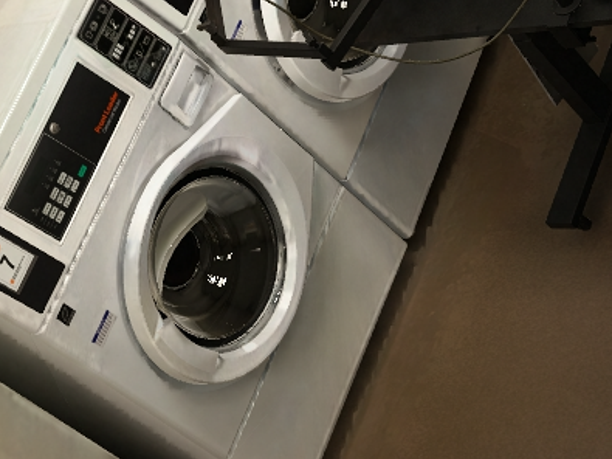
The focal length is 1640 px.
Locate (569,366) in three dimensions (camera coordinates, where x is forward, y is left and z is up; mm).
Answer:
(3445, -555, -289)

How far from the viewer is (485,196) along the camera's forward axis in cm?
387.8

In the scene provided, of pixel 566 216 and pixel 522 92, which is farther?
pixel 522 92

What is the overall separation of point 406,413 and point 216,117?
80.8 cm

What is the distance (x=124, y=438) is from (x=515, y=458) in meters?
0.87

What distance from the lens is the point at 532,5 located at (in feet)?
9.61

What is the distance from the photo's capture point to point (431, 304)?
379.8cm

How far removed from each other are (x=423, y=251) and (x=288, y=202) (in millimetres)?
507

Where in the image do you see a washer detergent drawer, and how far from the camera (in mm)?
(200, 79), 3398 mm

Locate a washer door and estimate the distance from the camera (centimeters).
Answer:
[202, 265], 357.4 centimeters

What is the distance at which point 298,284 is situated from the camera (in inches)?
139.39

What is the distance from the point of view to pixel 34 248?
312.1cm

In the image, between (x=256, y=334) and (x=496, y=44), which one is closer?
(x=256, y=334)

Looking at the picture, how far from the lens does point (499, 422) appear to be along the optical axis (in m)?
3.48

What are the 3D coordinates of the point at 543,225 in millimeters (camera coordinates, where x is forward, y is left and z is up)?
(3710, -537, 9)

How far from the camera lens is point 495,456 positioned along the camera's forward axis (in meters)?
3.44

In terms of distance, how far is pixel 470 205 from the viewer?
389.4 cm

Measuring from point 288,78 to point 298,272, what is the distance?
42.8 cm
